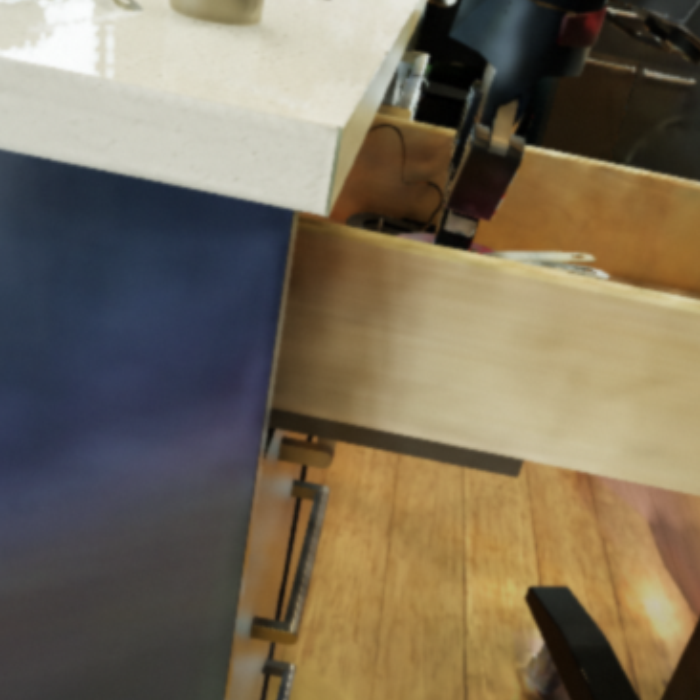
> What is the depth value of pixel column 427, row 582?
140.8 cm
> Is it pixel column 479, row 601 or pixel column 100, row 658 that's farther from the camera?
Pixel column 479, row 601
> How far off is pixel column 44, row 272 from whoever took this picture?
36.8 cm
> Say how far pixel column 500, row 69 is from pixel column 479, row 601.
113.7 cm
